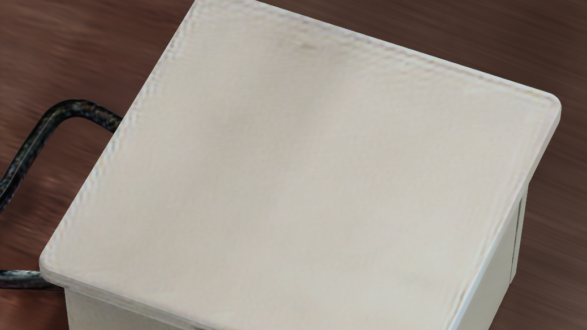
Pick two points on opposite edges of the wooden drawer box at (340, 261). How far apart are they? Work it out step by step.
True size ≈ 17.6 cm
Opposite edges: (91, 170), (493, 317)
Size in the image = √((493 - 91)² + (317 - 170)²) = 428 px
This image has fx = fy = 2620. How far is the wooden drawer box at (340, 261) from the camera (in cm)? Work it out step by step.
Depth = focal length · true size / size in the image = 2620 · 17.6 / 428 = 107.7 cm
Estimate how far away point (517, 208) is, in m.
1.055
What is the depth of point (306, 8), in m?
1.191
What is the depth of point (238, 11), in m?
1.046
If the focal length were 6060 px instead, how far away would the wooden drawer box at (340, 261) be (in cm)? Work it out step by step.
Depth = focal length · true size / size in the image = 6060 · 17.6 / 428 = 249.2 cm
